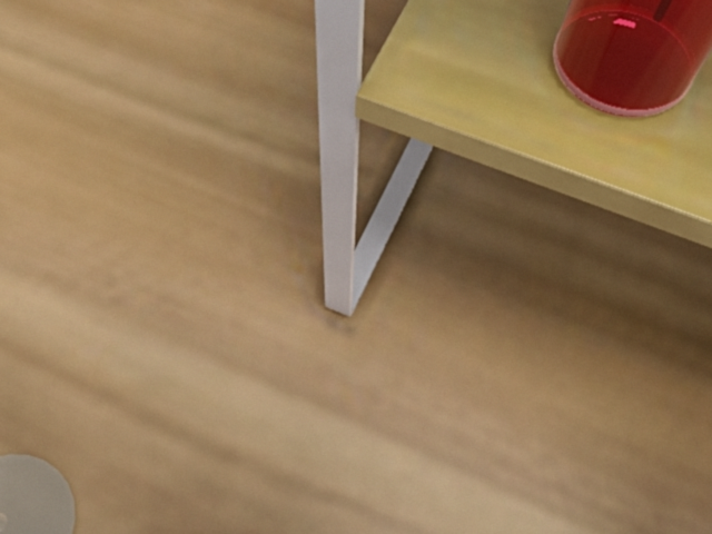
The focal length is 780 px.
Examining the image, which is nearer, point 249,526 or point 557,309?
point 249,526

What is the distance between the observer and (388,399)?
1.176ft

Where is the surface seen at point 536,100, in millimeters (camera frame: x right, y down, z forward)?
(52, -48, 225)

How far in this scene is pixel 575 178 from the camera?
215 mm

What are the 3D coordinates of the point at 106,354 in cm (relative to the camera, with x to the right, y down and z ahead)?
(-11.7, 4.1, 36.6)

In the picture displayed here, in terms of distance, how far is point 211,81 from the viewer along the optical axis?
440mm

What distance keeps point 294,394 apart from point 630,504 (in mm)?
156

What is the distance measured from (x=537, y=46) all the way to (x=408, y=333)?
0.173 m

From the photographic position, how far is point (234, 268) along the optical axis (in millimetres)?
387

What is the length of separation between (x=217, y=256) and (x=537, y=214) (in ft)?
0.544

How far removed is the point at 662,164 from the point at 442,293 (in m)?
0.178

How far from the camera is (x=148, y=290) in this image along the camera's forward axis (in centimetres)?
38.1

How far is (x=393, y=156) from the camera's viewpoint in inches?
16.52

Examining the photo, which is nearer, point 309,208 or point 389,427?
point 389,427

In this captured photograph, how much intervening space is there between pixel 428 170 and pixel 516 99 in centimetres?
19.2

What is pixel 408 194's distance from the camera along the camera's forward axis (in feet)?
1.327

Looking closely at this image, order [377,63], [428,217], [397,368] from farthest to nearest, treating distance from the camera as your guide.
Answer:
[428,217], [397,368], [377,63]

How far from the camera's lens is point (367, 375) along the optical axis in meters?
0.364

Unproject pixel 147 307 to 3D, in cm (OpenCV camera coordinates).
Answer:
(-10.1, 2.0, 37.7)

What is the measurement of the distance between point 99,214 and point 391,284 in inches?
6.04

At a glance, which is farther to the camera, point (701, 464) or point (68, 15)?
point (68, 15)

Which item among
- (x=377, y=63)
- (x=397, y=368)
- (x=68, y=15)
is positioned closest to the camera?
(x=377, y=63)

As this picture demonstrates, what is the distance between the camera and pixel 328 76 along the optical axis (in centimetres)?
22.4
